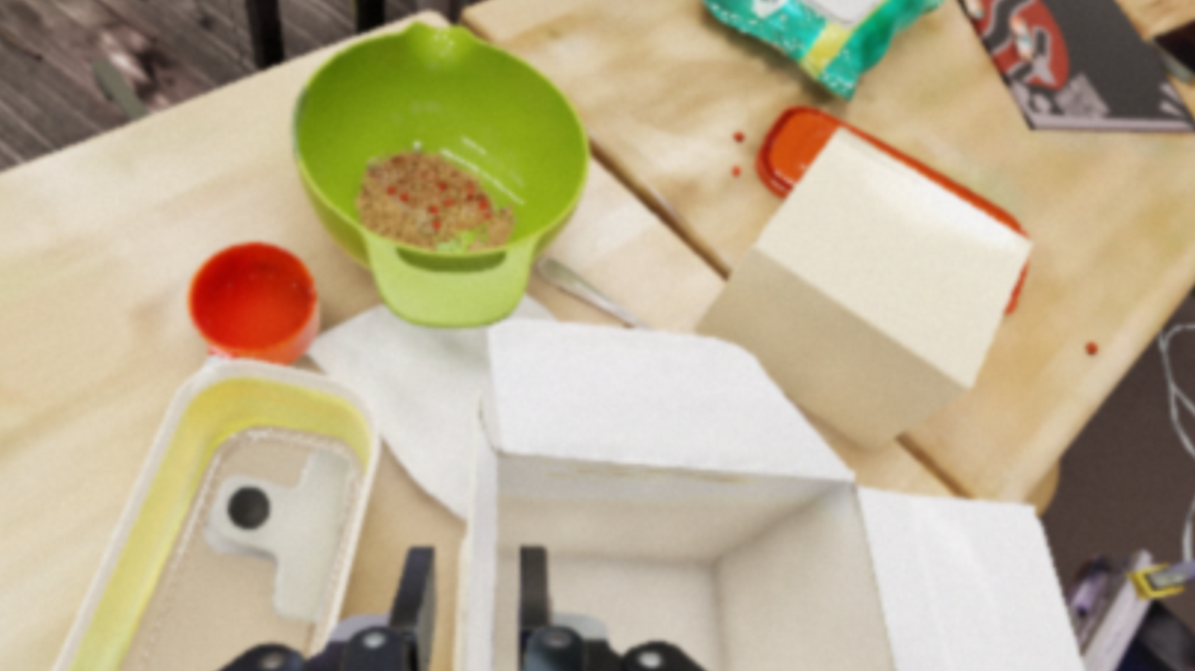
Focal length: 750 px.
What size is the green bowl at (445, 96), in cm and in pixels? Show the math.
Real size ≈ 18.6 cm
Opposite edges: (302, 90), (552, 244)
Size in pixels = √((552 − 302)² + (244 − 90)²) = 294 px
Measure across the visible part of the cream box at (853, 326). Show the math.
Real size ≈ 17.2 cm
Opposite edges: (799, 404), (947, 192)
Size in pixels = √((947 − 799)² + (404 − 192)²) = 259 px
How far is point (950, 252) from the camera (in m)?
0.48
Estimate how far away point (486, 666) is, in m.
0.26
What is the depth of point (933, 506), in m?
0.32
